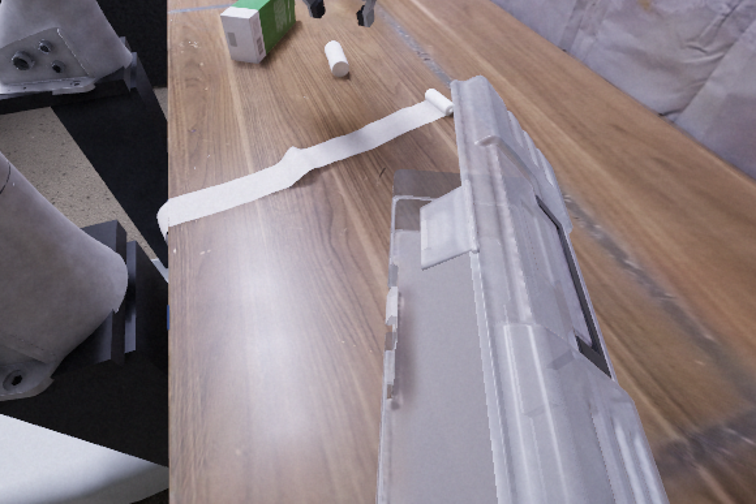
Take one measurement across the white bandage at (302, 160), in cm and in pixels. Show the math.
Real size ≈ 45.1 cm
Opposite edges: (159, 226), (443, 96)
Size in pixels = √((443 - 159)² + (226 - 96)²) = 312 px
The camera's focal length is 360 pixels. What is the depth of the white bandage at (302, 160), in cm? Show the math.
Distance from the camera = focal length × real size / size in pixels = 360 × 45.1 / 312 = 52.0 cm
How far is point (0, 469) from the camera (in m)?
0.703
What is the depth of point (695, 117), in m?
0.530
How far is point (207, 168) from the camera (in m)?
0.495
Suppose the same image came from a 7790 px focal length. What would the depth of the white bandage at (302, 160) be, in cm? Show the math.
Distance from the camera = focal length × real size / size in pixels = 7790 × 45.1 / 312 = 1126.1 cm
